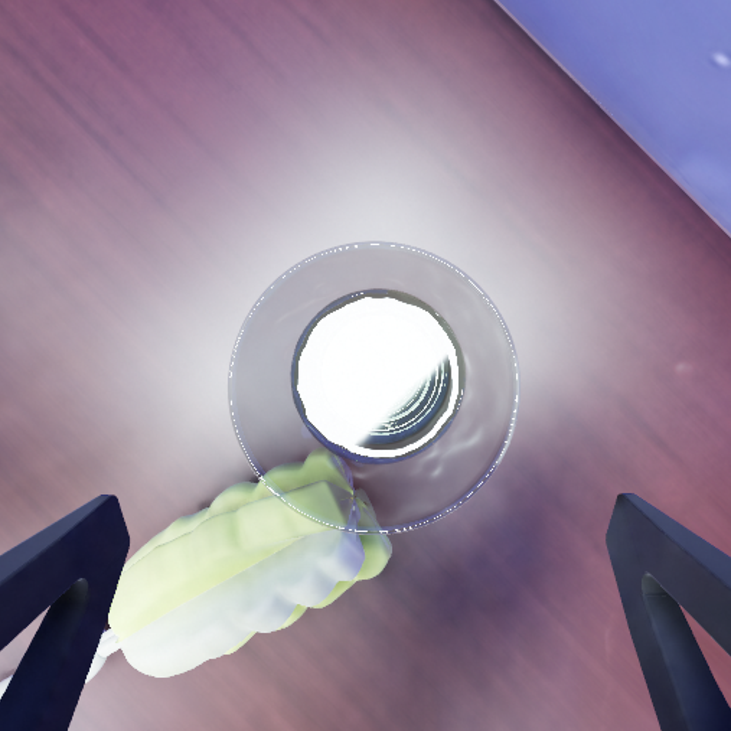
Tell me the distance from the camera to the spot at <658, 466>. Roughly is fine. I'd estimate 23 centimeters.
Give the depth of the glass tumbler seen at <410, 351> relative to the camera. Roughly is fine. I'd estimate 19 centimeters.
Work out whether the spot at <552, 137> or the spot at <186, 636> is the more distant one. The farther one is the spot at <552, 137>.
Estimate the camera's range to the spot at <195, 583>. Roughly is fine. It's roughly 19 centimeters from the lens.
How far away from the viewer does the spot at <281, 596> sit? Roughly is fine. Its depth is about 19 centimeters.
